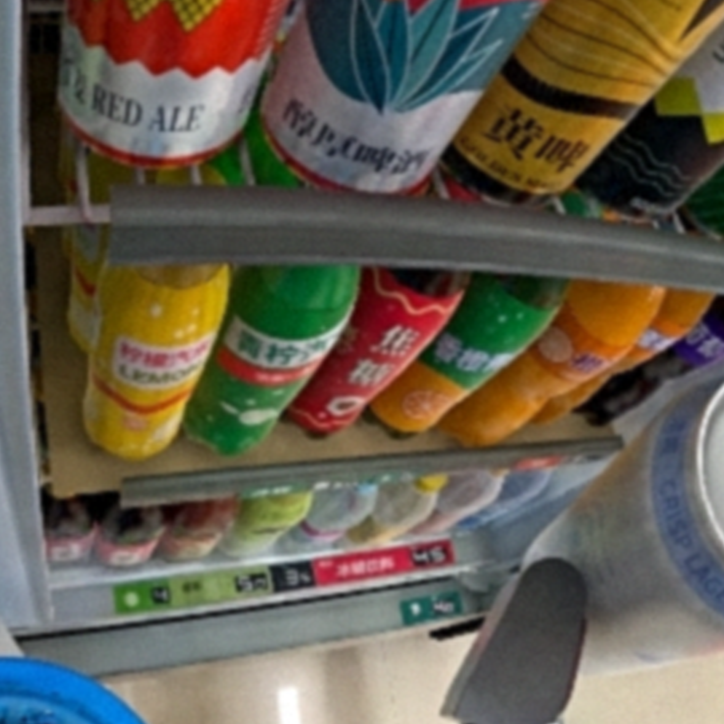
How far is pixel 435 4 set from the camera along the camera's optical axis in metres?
0.187

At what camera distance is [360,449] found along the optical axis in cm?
55.2

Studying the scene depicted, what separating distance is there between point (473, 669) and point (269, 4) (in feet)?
0.618

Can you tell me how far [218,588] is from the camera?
720mm

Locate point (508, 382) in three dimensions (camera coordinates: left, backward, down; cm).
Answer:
(-9.8, -50.5, 1.2)

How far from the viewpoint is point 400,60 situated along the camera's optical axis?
205 mm

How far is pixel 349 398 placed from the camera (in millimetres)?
469

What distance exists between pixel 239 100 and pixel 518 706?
0.640 ft

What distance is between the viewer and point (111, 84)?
20.4 centimetres

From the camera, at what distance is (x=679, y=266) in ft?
1.009

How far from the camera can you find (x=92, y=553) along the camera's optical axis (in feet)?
2.228

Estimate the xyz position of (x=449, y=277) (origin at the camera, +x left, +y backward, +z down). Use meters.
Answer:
(-0.043, -0.371, -0.042)

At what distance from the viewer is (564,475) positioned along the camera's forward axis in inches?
29.32

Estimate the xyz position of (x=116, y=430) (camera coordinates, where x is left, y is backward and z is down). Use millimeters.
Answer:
(146, -435, 39)
